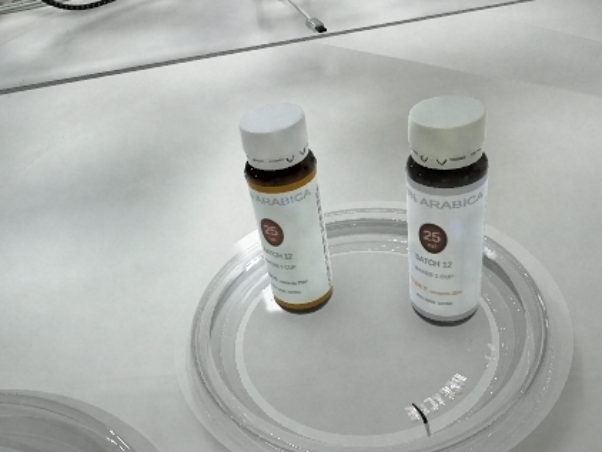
> Work out how far the white bottle seen at (435, 288) is from the camera's viewpoint.
The distance between the camera and the white bottle seen at (435, 288) comes out to 19.3 cm.
> which is nearer, the surface at (558, 2) or the surface at (567, 139)
Depth-wise, of the surface at (558, 2) and the surface at (567, 139), the nearer is the surface at (567, 139).
> How far does the camera sit from the surface at (164, 86)?
Relative to the camera, the surface at (164, 86) sits at a depth of 44.7 cm.
> I'm wondering how far the white bottle seen at (435, 288) is from the surface at (164, 86).
distance from the surface at (164, 86) to the white bottle seen at (435, 288) is roughly 32.3 cm
> Depth estimate for the surface at (230, 74), please.
The surface at (230, 74) is at a depth of 44.5 cm.
